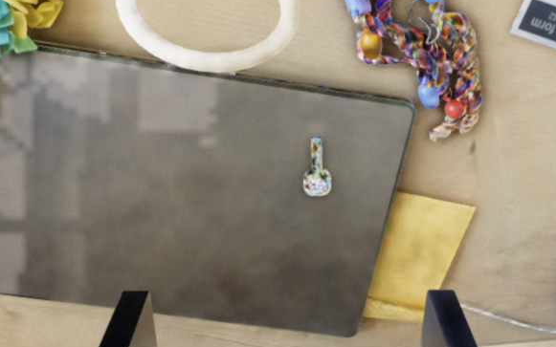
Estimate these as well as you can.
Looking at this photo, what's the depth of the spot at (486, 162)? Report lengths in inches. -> 19.2 in.
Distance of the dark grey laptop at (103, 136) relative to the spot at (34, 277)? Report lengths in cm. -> 16.5 cm.
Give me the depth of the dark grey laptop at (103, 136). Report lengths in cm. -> 46.5 cm.
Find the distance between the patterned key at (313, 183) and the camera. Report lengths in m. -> 0.476 m.
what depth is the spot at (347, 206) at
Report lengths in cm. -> 49.0 cm.
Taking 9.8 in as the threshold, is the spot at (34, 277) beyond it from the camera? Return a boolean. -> True
